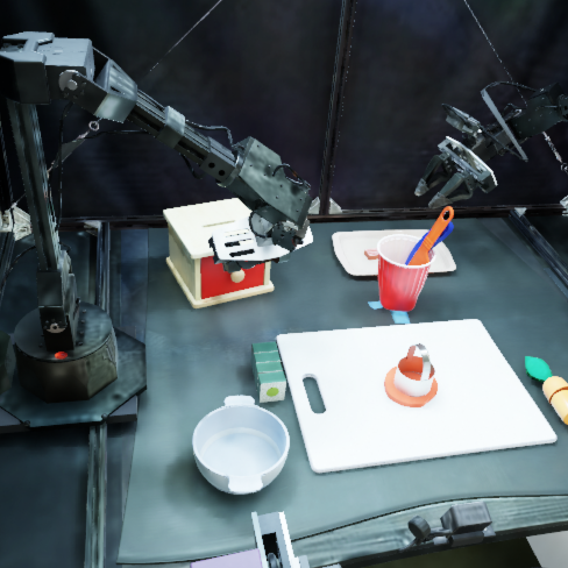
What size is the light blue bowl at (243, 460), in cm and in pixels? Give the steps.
Real span ~ 12.3 cm
Edges: (207, 480), (273, 413)
Apparent span = sqrt((273 - 207)**2 + (480 - 413)**2) = 94 px
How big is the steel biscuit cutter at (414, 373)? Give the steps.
Real span ~ 8.0 cm
Edges: (408, 395), (423, 345)
Apparent span = sqrt((423 - 408)**2 + (395 - 345)**2) = 52 px
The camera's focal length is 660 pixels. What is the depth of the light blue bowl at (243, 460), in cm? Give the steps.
Depth = focal length * real span / apparent span = 660 * 12.3 / 94 = 86.4 cm
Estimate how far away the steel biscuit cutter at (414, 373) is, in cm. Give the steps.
Depth = focal length * real span / apparent span = 660 * 8.0 / 52 = 101.5 cm
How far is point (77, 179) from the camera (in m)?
1.217
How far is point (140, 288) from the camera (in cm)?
113.7
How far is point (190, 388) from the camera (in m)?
0.962
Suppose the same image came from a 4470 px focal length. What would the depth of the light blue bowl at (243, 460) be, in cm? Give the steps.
Depth = focal length * real span / apparent span = 4470 * 12.3 / 94 = 584.9 cm
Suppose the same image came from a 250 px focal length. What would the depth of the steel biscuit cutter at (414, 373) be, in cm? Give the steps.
Depth = focal length * real span / apparent span = 250 * 8.0 / 52 = 38.5 cm
